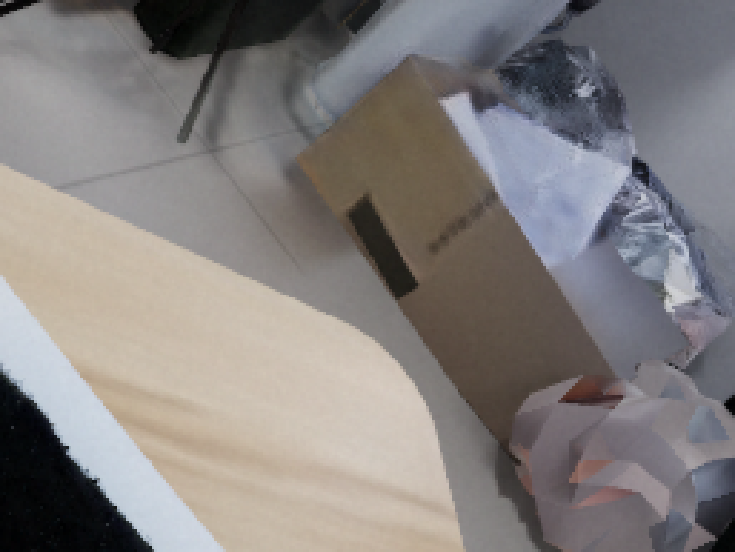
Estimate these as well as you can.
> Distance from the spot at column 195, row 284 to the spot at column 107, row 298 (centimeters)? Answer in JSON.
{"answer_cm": 4.7}
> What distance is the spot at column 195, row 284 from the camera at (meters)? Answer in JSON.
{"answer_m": 0.598}
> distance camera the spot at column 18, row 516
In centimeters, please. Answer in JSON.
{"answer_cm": 34.5}
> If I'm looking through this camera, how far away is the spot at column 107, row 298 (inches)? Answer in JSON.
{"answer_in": 22.0}
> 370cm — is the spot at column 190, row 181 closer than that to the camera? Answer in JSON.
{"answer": true}
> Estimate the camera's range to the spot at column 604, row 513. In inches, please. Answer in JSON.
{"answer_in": 79.2}
